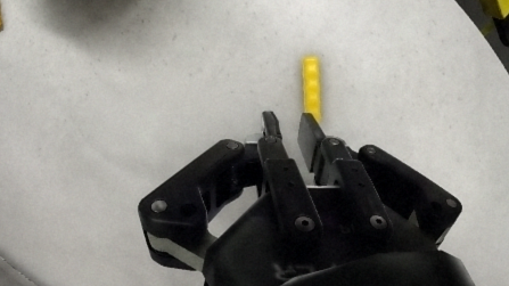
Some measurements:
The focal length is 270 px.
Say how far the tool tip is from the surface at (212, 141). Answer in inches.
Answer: 3.0 in.
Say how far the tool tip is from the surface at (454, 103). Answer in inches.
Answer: 7.1 in.
